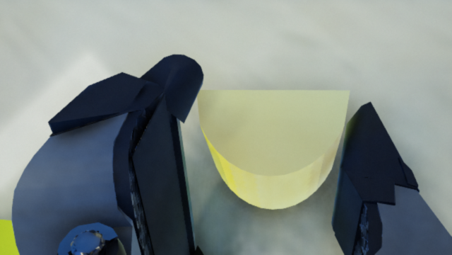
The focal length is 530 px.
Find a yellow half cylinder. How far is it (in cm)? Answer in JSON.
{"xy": [286, 147], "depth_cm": 11.3}
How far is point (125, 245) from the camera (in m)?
0.085
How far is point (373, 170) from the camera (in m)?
0.108
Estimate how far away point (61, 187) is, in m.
0.085
